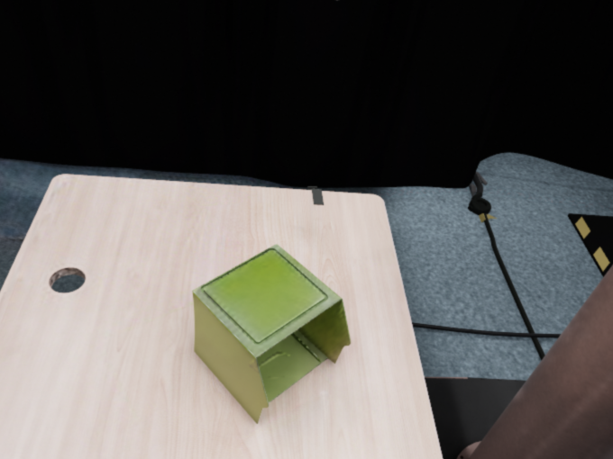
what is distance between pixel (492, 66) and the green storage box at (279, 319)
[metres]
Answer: 1.47
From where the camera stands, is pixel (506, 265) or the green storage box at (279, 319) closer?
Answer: green storage box at (279, 319)
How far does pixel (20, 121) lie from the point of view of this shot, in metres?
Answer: 1.86
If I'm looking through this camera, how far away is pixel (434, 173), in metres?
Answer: 2.10
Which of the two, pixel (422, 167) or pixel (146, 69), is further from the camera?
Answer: pixel (422, 167)
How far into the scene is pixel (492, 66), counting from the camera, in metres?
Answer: 1.81
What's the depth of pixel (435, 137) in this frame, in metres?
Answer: 2.00
